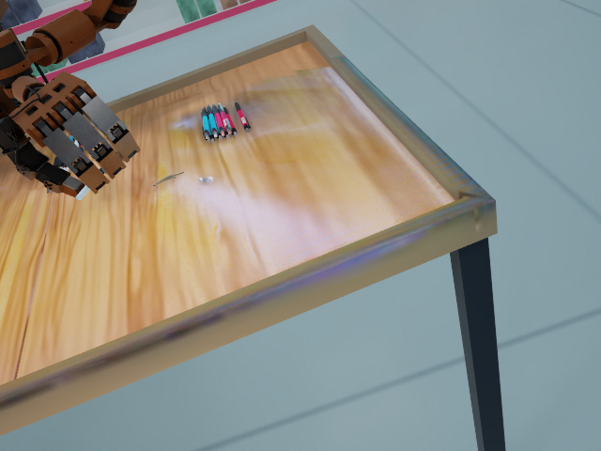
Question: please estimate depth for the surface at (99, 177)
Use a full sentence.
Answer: Relative to the camera, the surface at (99, 177) sits at a depth of 85.7 cm.

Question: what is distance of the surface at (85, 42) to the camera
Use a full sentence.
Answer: From the viewpoint of this photo, the surface at (85, 42) is 113.6 cm away.

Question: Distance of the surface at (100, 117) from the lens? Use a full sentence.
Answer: Judging by eye, the surface at (100, 117) is 82.0 cm from the camera.

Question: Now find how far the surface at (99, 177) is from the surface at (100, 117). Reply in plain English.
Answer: Straight-line distance, the surface at (100, 117) to the surface at (99, 177): 9.5 cm.

